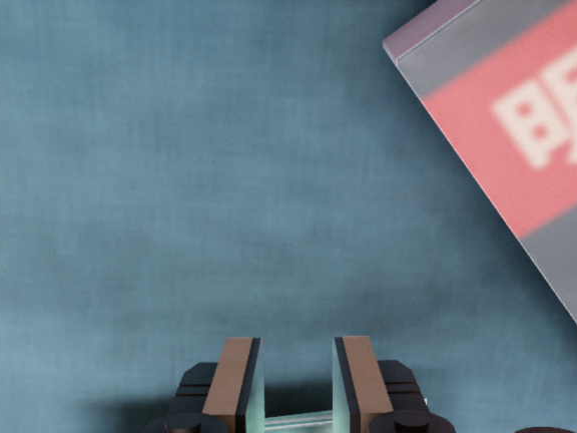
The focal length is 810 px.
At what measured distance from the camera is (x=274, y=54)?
17.6 cm

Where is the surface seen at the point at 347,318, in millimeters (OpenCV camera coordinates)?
(15, 26, 204)

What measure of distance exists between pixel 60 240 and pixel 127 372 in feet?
0.131

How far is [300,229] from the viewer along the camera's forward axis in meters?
0.193

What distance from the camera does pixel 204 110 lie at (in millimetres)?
180

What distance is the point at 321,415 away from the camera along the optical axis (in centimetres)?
19.3

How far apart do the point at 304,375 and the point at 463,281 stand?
48mm

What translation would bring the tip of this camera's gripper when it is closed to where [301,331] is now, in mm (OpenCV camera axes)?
(1, -5, 53)

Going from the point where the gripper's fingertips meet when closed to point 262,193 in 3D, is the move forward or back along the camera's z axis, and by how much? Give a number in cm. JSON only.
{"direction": "forward", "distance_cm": 3.7}

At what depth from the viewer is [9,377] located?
207mm

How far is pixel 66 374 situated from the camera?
0.207 meters

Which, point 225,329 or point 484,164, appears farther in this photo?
point 225,329

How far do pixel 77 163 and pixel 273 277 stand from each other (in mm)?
54

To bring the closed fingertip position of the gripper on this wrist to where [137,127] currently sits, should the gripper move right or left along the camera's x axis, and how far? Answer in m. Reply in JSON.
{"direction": "left", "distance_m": 0.035}

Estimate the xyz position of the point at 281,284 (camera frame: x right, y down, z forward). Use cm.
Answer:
(-0.2, 1.7, 19.9)

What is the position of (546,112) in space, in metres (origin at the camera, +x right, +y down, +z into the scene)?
(0.052, -0.021, 0.164)

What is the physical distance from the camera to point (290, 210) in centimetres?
19.1

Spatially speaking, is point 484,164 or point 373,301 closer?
point 484,164

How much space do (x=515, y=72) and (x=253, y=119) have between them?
5.7 centimetres

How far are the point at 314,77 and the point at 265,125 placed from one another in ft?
0.050

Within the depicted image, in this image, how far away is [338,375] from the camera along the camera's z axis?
143mm

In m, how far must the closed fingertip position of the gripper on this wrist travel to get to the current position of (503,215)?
0.060

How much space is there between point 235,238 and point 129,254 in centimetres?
2.6

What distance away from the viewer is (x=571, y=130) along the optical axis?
0.543 ft
